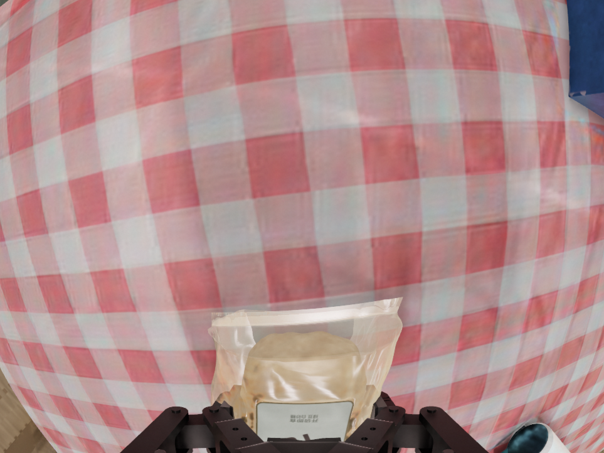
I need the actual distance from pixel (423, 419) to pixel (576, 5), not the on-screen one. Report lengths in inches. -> 11.3
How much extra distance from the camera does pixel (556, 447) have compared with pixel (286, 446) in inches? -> 3.0
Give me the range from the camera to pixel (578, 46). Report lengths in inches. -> 5.1
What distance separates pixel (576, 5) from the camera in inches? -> 4.7
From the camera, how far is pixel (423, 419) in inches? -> 4.7
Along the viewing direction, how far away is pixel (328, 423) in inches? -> 5.2
